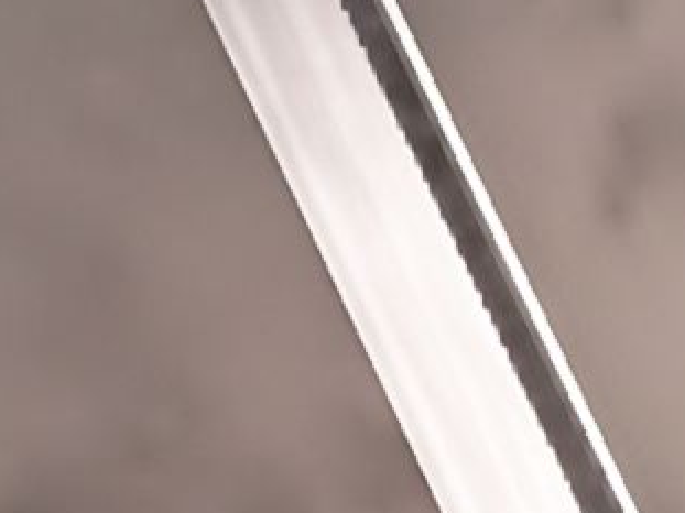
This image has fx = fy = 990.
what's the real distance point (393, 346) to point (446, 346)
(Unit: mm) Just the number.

6

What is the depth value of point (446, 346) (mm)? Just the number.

116

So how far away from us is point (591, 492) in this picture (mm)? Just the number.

113

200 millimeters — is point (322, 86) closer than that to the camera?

yes

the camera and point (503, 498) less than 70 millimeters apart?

no

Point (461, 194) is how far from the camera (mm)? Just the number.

117

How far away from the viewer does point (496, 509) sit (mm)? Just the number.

114

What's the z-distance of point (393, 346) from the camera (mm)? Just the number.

117

